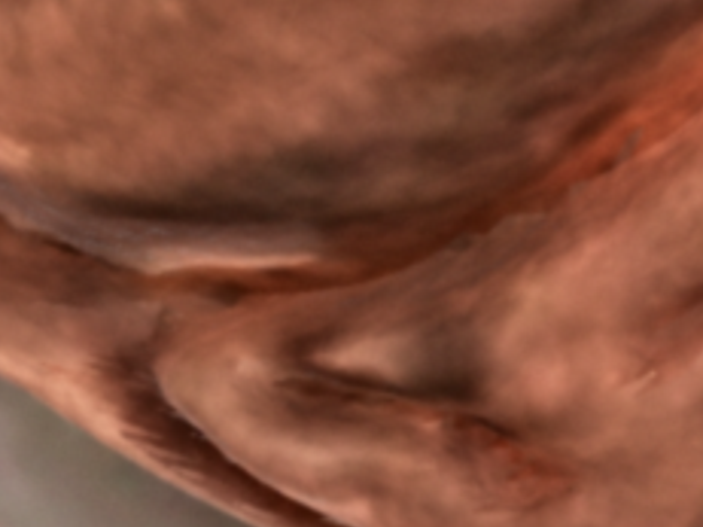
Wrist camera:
In the real scene, the point at x=683, y=519 and the point at x=552, y=184 are separated by 2.9 cm, point to point.
The distance between the camera and the point at x=406, y=284 comes out to 14.3 cm.
A straight line from the point at x=223, y=382 to the point at x=406, y=284 would be 1.7 cm long.
The z-distance from the camera to the point at x=223, y=382 is 13.9 cm.
In camera coordinates, the point at x=683, y=519 has a depth of 13.9 cm.
